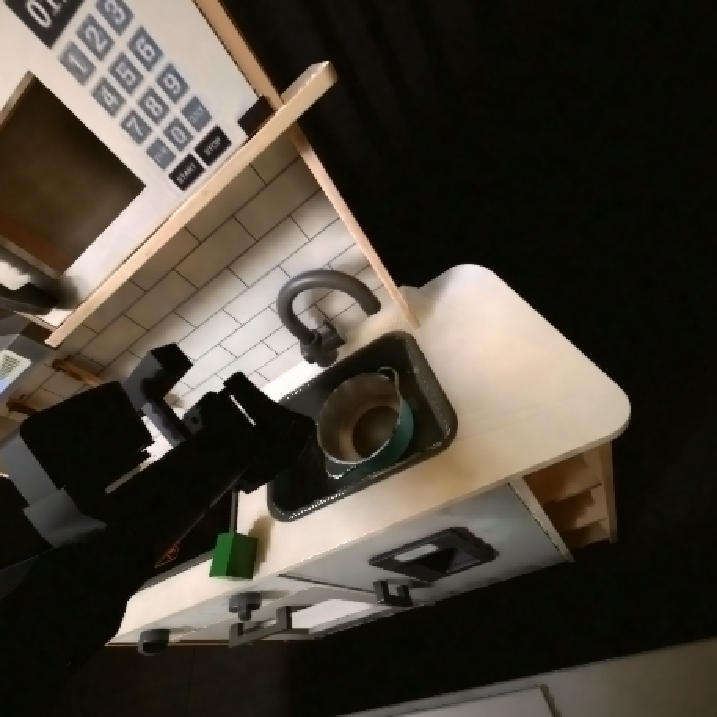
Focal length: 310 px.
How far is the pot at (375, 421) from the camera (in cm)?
39.1
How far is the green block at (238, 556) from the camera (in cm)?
33.2
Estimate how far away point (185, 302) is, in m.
0.40
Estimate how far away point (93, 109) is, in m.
0.20
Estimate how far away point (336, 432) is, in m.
0.44
